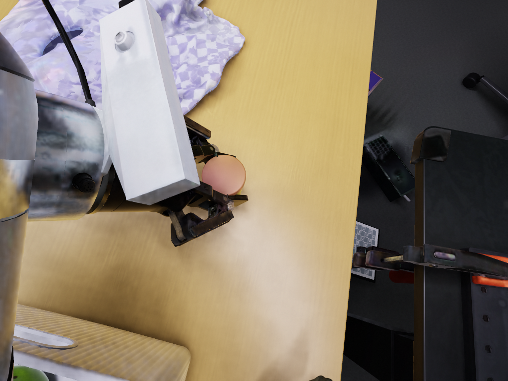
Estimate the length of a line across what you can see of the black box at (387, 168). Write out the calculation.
True size ≈ 27.9 cm
Opposite edges: (369, 142), (410, 201)
Size in the image = √((410 - 369)² + (201 - 142)²) = 72 px
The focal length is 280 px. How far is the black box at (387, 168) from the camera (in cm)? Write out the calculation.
Distance from the camera = focal length · true size / size in the image = 280 · 27.9 / 72 = 108.5 cm
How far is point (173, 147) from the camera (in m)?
0.16
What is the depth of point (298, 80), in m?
0.44
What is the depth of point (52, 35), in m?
0.40
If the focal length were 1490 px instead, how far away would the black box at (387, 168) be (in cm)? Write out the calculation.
Distance from the camera = focal length · true size / size in the image = 1490 · 27.9 / 72 = 577.4 cm
